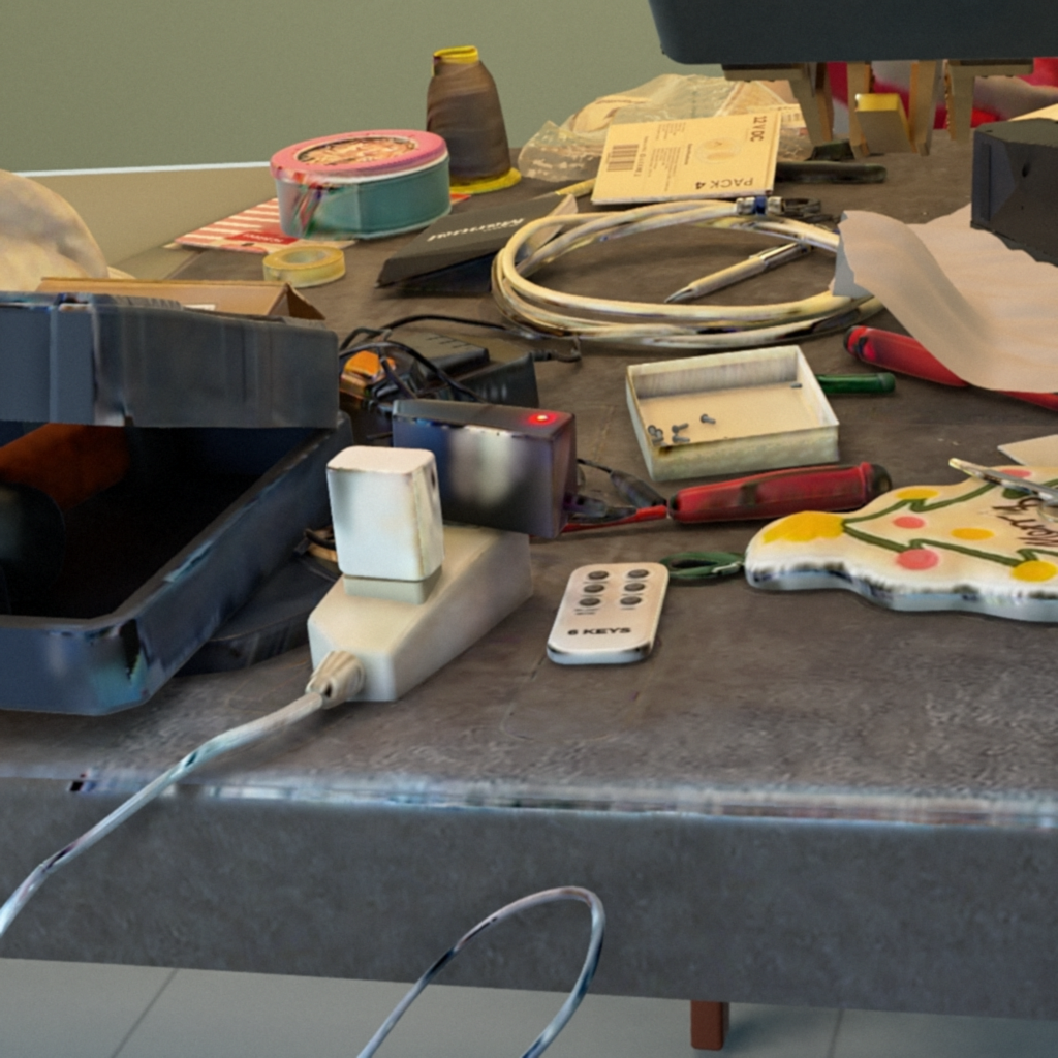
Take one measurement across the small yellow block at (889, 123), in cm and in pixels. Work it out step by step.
Physical span ~ 2.0 cm
Edge pixels: (859, 123), (908, 123)
Span in the image = 908 - 859 = 49 px
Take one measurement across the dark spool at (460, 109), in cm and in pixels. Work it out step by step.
Physical span ~ 9.9 cm
Edge pixels: (444, 48), (483, 191)
Span in the image = sqrt((483 - 444)**2 + (191 - 48)**2) = 148 px
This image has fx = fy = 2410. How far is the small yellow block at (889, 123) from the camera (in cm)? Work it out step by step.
Depth = focal length * physical span / span in the image = 2410 * 2.0 / 49 = 98.4 cm
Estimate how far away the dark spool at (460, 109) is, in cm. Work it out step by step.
Depth = focal length * physical span / span in the image = 2410 * 9.9 / 148 = 161.2 cm
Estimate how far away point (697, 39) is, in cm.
77.6
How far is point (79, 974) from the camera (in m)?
2.144
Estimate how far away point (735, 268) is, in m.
1.297
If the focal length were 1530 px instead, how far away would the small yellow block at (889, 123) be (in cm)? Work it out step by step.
Depth = focal length * physical span / span in the image = 1530 * 2.0 / 49 = 62.4 cm
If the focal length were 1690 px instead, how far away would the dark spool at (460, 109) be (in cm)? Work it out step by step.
Depth = focal length * physical span / span in the image = 1690 * 9.9 / 148 = 113.0 cm
